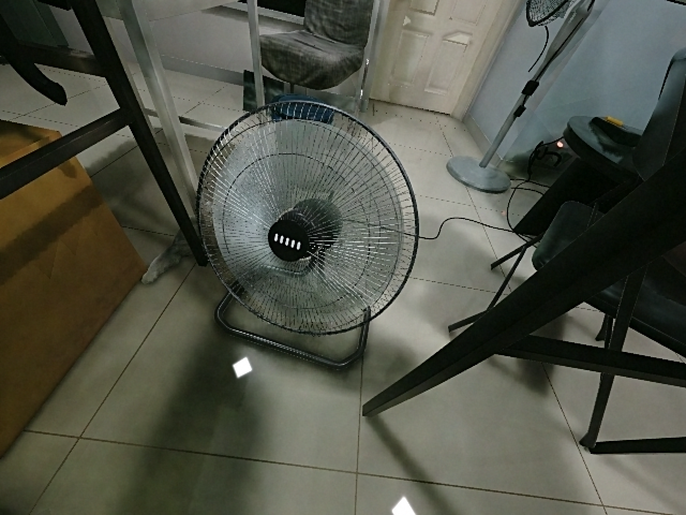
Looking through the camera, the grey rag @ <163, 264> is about 0.791 m away.
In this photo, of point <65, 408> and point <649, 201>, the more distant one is point <65, 408>.
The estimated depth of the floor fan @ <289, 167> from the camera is 0.486 m.
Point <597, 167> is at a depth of 0.949 m.
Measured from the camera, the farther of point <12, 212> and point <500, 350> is point <12, 212>.
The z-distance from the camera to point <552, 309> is 0.186 m.
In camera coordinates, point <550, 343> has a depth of 0.254 m.
